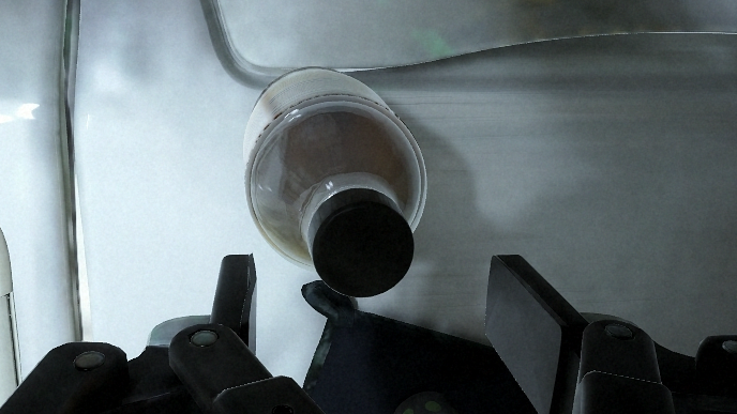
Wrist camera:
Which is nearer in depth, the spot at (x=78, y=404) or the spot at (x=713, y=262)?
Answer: spot at (x=78, y=404)
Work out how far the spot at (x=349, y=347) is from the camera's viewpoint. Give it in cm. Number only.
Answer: 39.9
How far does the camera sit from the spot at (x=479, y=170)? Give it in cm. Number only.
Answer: 39.0
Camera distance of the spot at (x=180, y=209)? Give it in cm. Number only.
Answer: 36.9
